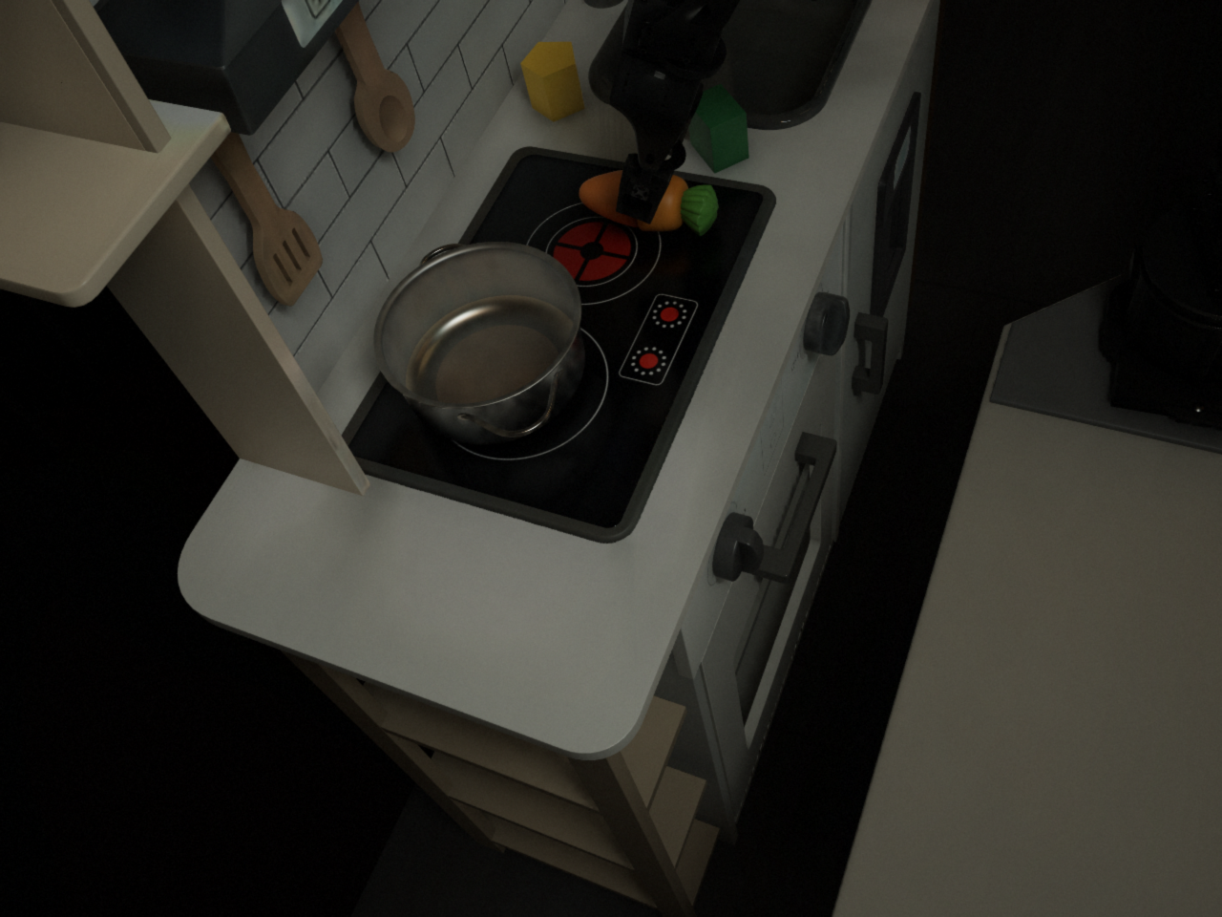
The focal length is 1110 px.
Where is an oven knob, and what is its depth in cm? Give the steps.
Pixel: (831, 332)
Edges: (820, 354), (832, 294)
Apparent size = √((832 − 820)² + (354 − 294)²) = 61 px
Physical size ≈ 4.0 cm
Depth = focal length × physical size ÷ apparent size = 1110 × 4.0 ÷ 61 = 72.8 cm
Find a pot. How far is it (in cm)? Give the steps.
Pixel: (514, 361)
Edges: (374, 349), (582, 337)
Apparent size = √((582 − 374)² + (349 − 337)²) = 208 px
Physical size ≈ 11.9 cm
Depth = focal length × physical size ÷ apparent size = 1110 × 11.9 ÷ 208 = 63.5 cm
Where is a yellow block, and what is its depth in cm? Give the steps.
Pixel: (544, 77)
Edges: (543, 42), (560, 119)
Apparent size = √((560 − 543)² + (119 − 42)²) = 79 px
Physical size ≈ 5.4 cm
Depth = focal length × physical size ÷ apparent size = 1110 × 5.4 ÷ 79 = 75.9 cm
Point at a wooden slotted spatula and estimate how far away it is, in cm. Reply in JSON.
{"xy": [292, 244], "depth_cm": 60.7}
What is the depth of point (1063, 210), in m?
1.40
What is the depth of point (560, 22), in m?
0.86
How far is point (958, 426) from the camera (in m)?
1.26
